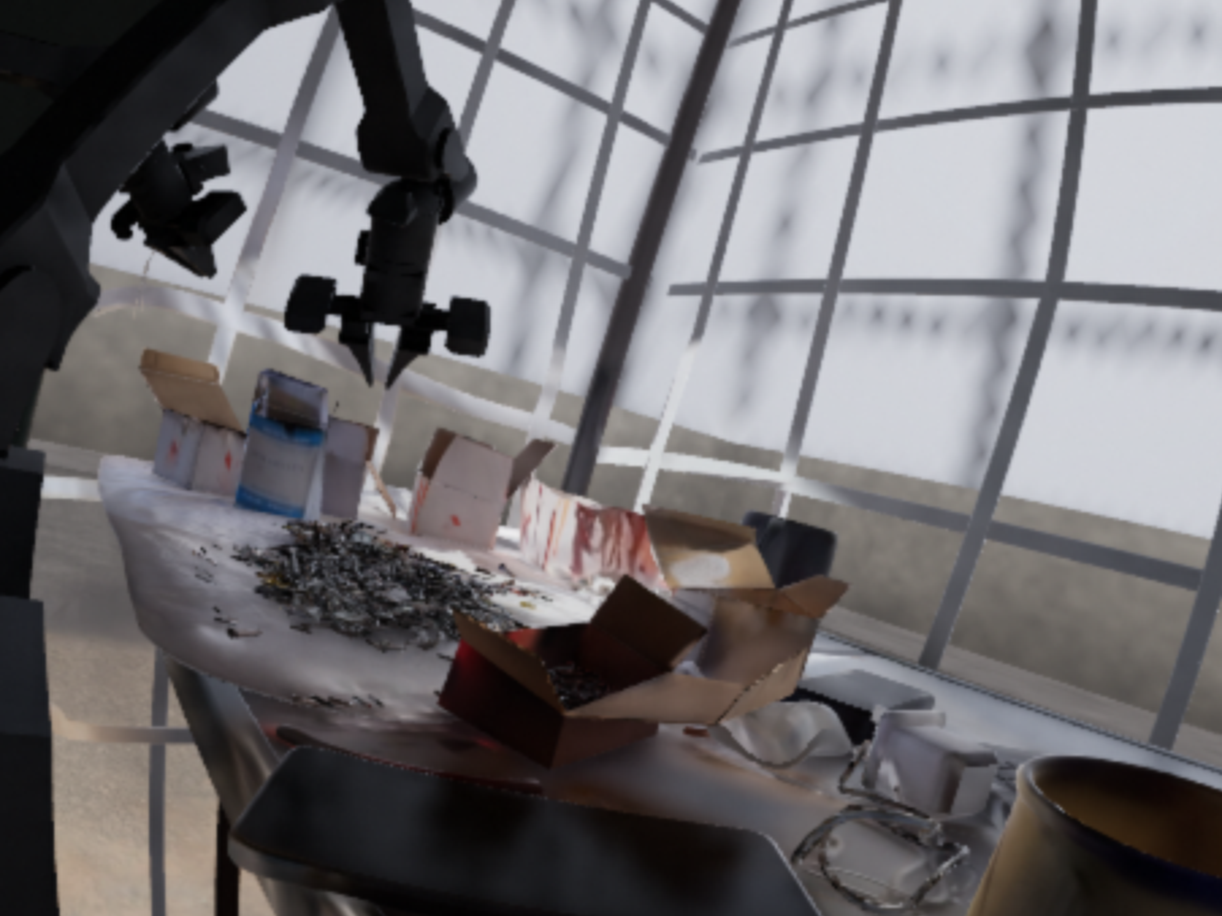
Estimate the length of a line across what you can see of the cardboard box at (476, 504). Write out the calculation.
Real span ~ 10.1 cm
Opposite edges: (469, 544), (489, 445)
Span in pixels = sqrt((489 - 469)**2 + (544 - 445)**2) = 101 px
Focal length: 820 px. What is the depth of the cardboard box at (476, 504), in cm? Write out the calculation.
Distance from the camera = focal length * real span / span in pixels = 820 * 10.1 / 101 = 82.0 cm
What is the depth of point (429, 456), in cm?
87.7
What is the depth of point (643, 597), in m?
0.385
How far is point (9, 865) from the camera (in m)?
0.174
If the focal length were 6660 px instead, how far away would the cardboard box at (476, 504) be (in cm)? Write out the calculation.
Distance from the camera = focal length * real span / span in pixels = 6660 * 10.1 / 101 = 666.0 cm
